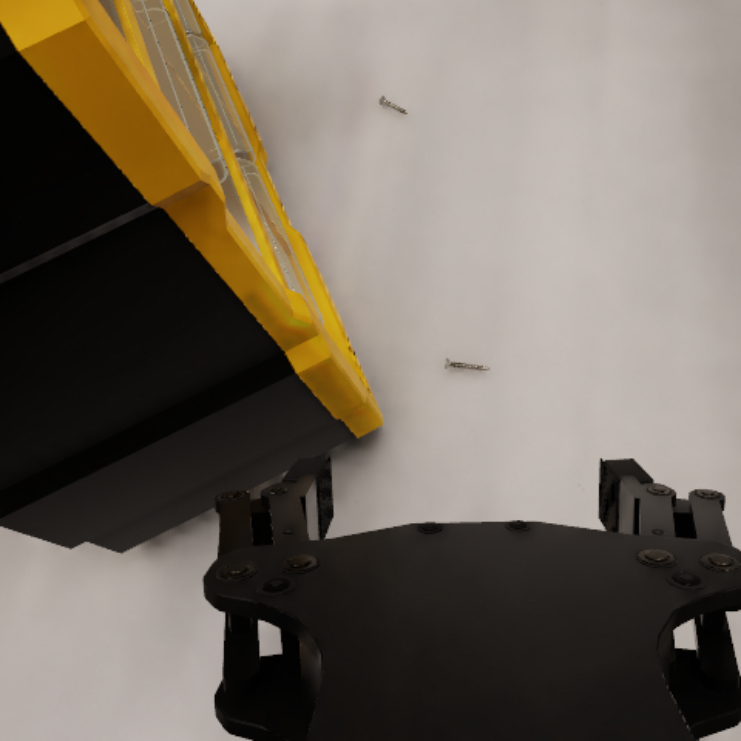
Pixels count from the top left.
Q: how far r the fingers from the spot at (x=42, y=516)
A: 0.206 meters
Q: how far r the fingers from the spot at (x=22, y=636)
A: 0.319 meters
Q: how far r the fingers from the spot at (x=471, y=436)
A: 0.184 meters
